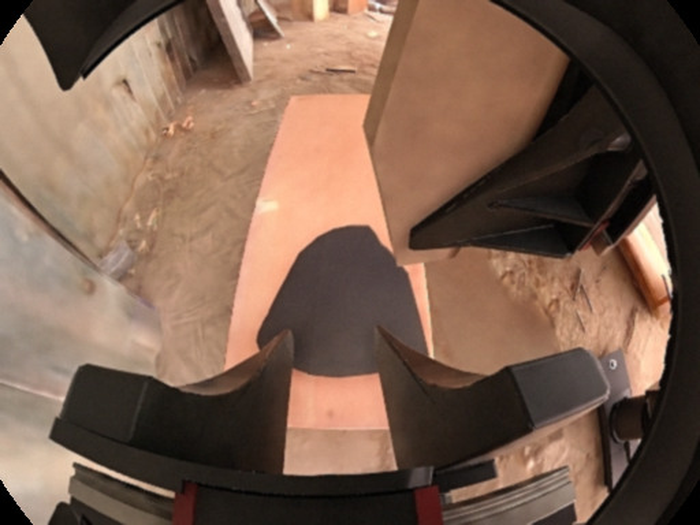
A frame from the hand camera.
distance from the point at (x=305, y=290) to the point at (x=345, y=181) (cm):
10.3
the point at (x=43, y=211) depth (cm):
22.3
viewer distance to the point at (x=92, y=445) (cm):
2.2
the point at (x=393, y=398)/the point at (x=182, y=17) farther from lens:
point at (x=182, y=17)
